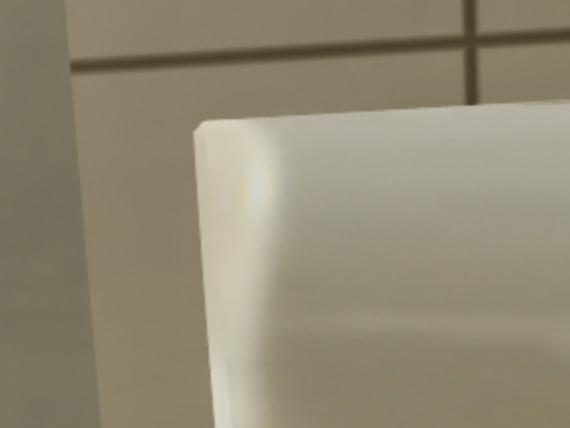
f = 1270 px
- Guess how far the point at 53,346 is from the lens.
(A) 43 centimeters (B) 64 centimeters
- (A)
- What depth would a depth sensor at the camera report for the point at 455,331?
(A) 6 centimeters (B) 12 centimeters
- (B)
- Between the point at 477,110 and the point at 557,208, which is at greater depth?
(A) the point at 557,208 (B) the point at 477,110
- (B)
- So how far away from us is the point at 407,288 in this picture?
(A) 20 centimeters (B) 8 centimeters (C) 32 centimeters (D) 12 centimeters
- (D)
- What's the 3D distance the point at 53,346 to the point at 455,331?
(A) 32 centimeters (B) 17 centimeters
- (A)
